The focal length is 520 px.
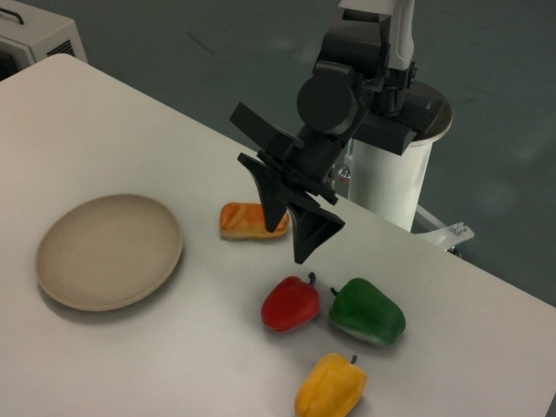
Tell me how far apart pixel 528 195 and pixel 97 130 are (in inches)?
65.19

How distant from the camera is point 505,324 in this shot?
728 millimetres

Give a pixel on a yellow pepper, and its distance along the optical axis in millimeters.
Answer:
(320, 397), 602 millimeters

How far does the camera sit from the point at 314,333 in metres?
0.72

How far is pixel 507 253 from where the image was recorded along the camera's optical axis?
1.83 metres

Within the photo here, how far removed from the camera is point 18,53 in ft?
6.62

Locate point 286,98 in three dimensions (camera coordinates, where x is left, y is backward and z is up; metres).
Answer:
(-0.039, -2.477, 0.520)

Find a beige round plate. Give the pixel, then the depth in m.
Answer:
(136,240), 0.837 m

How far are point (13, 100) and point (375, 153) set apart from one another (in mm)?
791

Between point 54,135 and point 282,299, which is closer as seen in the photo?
point 282,299

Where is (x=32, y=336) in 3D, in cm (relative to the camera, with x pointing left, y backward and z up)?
(34.2, -72.9, -17.9)

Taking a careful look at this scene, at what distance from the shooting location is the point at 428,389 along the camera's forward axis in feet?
2.19

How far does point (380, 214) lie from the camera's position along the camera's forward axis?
1.30 meters

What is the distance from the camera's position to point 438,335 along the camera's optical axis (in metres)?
0.72

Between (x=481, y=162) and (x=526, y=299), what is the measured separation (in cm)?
151.0

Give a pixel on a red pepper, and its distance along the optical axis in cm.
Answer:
(301,304), 70.0 cm

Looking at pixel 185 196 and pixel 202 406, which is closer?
pixel 202 406

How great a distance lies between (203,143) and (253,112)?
0.44m

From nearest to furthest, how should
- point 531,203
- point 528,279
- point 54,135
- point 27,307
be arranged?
point 27,307 < point 54,135 < point 528,279 < point 531,203

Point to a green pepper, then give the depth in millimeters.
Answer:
(369,307), 679 millimeters

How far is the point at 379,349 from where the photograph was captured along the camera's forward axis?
2.317ft
